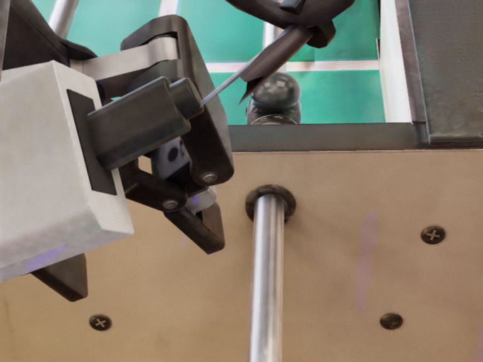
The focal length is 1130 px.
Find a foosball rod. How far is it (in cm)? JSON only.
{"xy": [272, 230], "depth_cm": 56.8}
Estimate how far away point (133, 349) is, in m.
0.666
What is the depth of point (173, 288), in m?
0.636
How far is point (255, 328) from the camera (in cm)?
51.4
